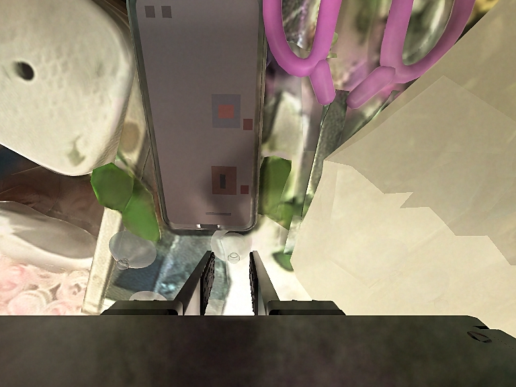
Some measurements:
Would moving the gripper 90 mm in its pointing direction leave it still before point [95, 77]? Yes.
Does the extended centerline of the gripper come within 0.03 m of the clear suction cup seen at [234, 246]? Yes.
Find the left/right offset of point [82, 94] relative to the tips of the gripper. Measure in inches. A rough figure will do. Best guess: 9 in to the left.
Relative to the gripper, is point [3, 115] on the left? Yes.
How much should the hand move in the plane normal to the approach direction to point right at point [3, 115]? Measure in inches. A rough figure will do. In the tool frame, pointing the fingers straight at point [3, 115] calls for a shift of 14 in to the left and 7 in up.
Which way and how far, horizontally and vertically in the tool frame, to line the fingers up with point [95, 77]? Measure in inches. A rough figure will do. Shift 8 in to the left and 9 in up.
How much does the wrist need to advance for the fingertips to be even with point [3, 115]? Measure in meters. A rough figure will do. Estimated 0.16 m.
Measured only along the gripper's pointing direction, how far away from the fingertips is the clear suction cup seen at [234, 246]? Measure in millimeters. It's 5 mm.
